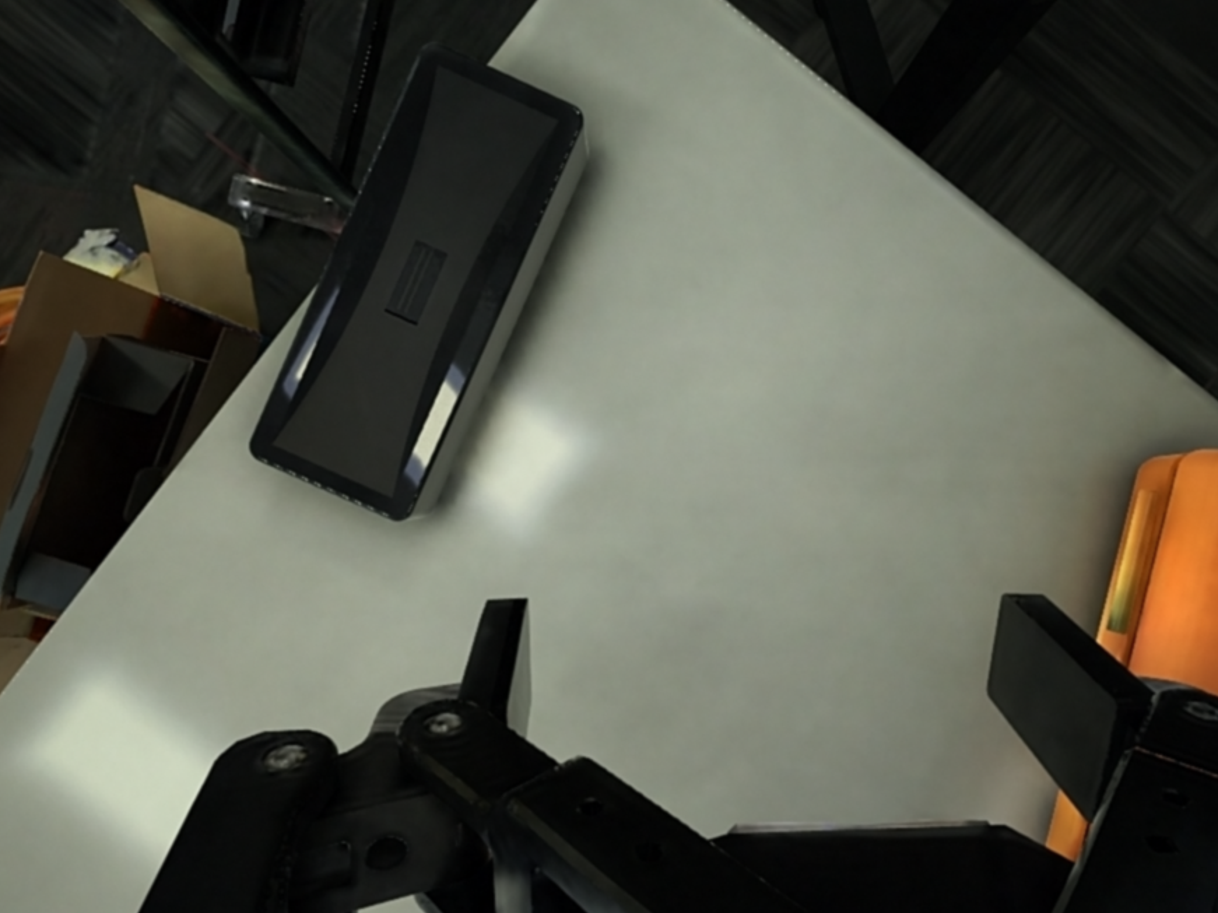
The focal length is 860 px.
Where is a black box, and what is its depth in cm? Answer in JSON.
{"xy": [416, 281], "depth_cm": 23.4}
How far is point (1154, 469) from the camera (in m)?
0.254
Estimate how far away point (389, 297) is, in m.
0.234
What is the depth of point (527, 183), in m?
0.232
